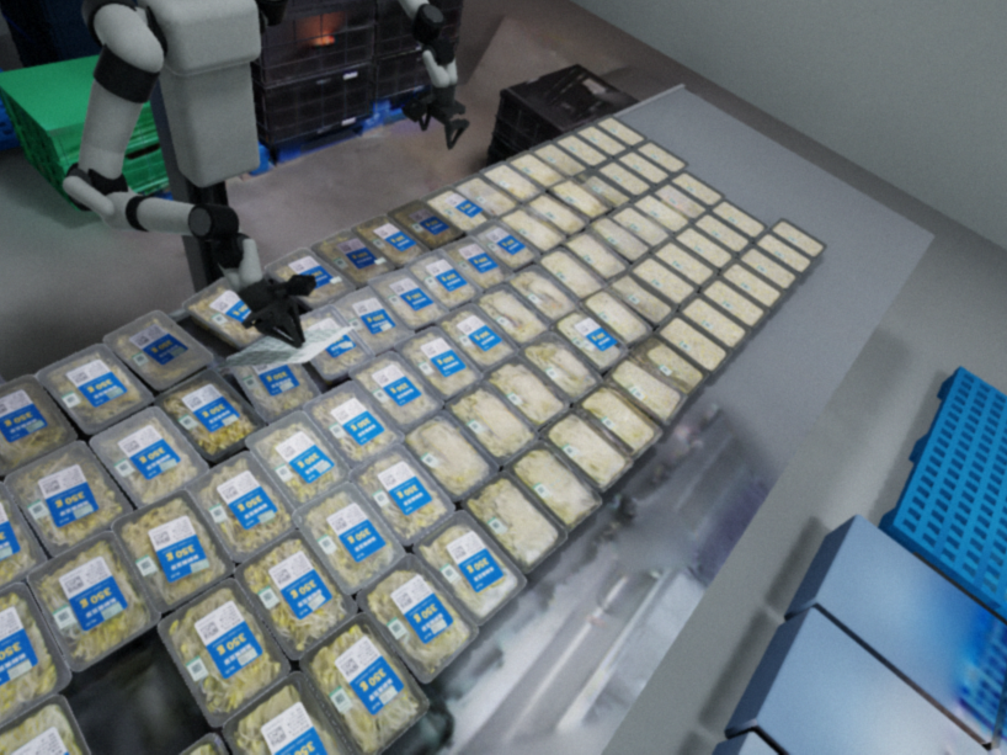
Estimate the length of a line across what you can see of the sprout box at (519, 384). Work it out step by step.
True size ≈ 18.3 cm
Opposite edges: (497, 364), (555, 418)
Size in the image = √((555 − 497)² + (418 − 364)²) = 79 px
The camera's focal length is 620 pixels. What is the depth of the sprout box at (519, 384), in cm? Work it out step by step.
Distance from the camera = focal length × true size / size in the image = 620 × 18.3 / 79 = 143.6 cm
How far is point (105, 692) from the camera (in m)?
0.900
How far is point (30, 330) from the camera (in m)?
2.147
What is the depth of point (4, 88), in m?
2.205
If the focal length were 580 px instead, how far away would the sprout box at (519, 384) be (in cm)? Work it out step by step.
Distance from the camera = focal length × true size / size in the image = 580 × 18.3 / 79 = 134.4 cm
